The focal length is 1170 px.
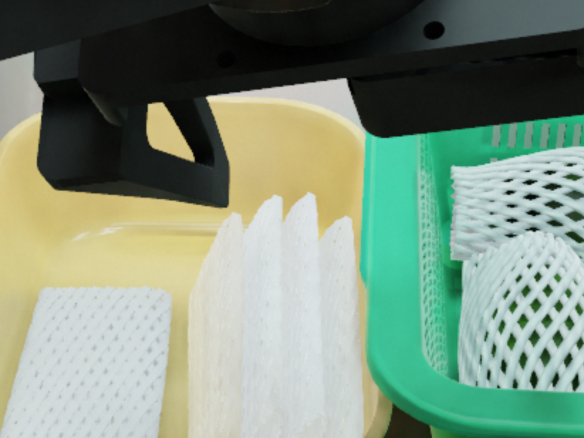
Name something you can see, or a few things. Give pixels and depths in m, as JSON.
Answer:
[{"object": "white foam net", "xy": [114, 387], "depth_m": 0.460}]

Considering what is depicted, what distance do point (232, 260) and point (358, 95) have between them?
226mm

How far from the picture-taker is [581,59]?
8.70 inches

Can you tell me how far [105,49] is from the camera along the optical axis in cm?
23.6

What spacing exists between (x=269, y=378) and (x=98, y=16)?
0.965ft

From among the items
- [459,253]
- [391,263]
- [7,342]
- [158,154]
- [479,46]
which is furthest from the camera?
[459,253]

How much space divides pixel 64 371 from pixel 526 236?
0.194m

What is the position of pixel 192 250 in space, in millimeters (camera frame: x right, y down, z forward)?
(-47, 15, 553)

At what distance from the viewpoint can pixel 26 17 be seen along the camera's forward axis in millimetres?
115

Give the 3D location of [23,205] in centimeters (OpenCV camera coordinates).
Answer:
(-12.0, -0.6, 52.0)

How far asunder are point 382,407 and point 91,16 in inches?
10.83

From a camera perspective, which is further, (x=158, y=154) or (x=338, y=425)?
(x=338, y=425)

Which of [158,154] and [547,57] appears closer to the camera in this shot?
[547,57]

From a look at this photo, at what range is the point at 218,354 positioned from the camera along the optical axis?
16.49 inches

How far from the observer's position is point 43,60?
0.878ft

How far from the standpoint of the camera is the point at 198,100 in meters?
0.315

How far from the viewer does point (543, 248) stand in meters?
0.467

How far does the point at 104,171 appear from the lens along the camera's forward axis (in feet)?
0.847
